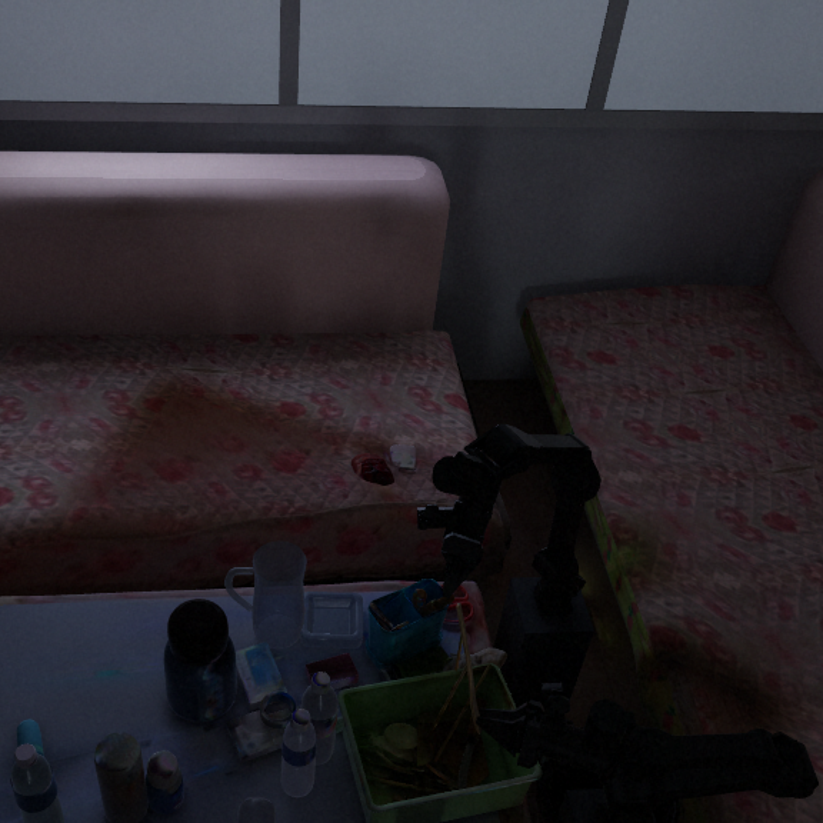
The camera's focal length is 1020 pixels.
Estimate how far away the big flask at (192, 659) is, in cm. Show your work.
Physical size ≈ 12.6 cm
Opposite edges: (164, 662), (235, 657)
Size in pixels = √((235 − 164)² + (662 − 657)²) = 71 px
Depth = focal length × physical size / size in pixels = 1020 × 12.6 / 71 = 181.0 cm
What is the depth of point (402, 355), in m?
2.835
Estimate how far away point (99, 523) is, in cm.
231.3
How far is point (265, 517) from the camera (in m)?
2.352
